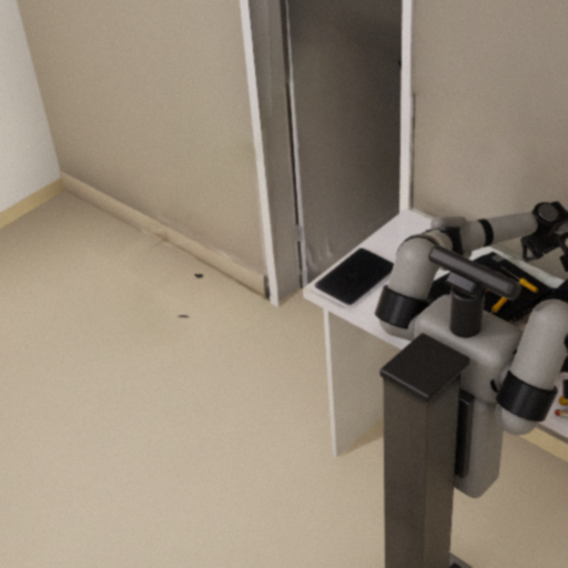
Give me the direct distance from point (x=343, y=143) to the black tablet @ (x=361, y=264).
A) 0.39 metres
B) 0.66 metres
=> B
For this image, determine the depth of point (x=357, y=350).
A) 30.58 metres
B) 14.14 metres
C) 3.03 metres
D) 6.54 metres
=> C
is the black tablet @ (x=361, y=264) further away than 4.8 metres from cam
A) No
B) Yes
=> A
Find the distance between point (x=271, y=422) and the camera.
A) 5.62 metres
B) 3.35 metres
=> B
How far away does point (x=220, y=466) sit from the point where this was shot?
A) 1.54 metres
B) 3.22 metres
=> B
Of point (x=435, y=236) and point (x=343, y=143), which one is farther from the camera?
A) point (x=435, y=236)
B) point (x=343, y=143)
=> B
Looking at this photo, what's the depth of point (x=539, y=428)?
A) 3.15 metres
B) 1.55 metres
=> A
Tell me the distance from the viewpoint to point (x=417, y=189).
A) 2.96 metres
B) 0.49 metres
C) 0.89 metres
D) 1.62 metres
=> A
